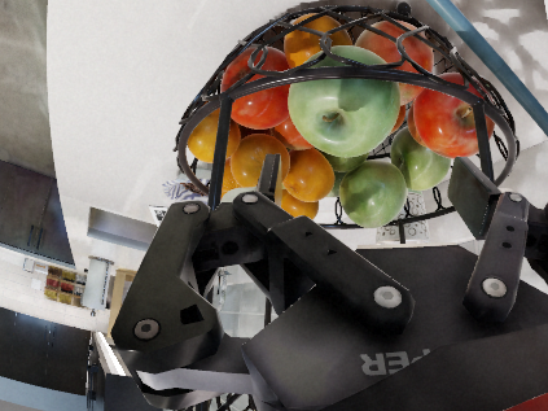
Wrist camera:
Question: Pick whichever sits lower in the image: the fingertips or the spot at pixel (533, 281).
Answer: the spot at pixel (533, 281)

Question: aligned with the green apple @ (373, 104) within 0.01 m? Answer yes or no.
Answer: no

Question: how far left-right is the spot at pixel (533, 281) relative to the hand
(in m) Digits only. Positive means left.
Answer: -0.274

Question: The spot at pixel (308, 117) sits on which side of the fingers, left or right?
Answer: left

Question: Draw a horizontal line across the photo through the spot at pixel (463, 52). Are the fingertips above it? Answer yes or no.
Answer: no

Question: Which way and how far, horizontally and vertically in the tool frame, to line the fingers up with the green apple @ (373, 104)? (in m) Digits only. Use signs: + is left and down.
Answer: (-0.009, -0.019)

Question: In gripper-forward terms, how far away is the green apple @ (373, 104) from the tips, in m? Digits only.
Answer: 0.039

